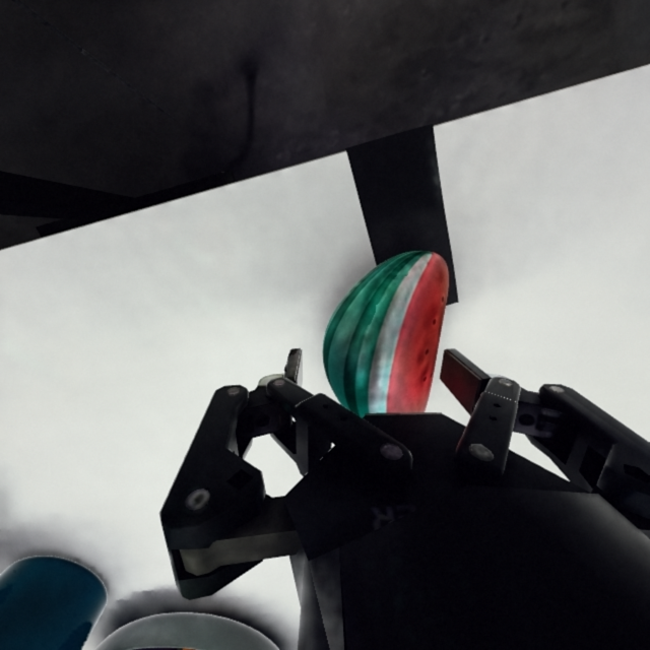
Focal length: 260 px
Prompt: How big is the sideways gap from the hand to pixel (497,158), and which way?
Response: Right by 0.077 m

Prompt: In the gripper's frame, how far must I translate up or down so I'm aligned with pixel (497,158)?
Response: Up by 0.118 m

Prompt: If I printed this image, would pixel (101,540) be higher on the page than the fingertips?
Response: No

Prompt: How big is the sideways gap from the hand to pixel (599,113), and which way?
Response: Right by 0.131 m

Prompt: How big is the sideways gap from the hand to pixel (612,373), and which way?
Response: Right by 0.196 m

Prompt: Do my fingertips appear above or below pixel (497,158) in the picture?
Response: Below

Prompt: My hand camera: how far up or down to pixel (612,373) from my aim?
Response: Down by 0.027 m

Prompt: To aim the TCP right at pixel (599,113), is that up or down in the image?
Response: Up

